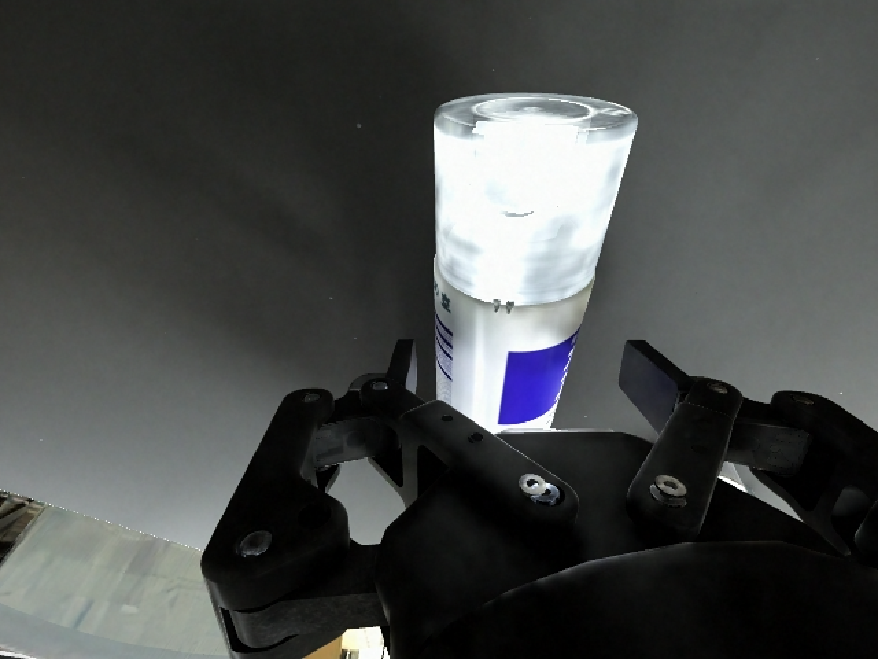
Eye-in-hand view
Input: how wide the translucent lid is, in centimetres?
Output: 5.3cm
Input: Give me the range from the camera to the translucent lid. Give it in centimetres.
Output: 11.3cm
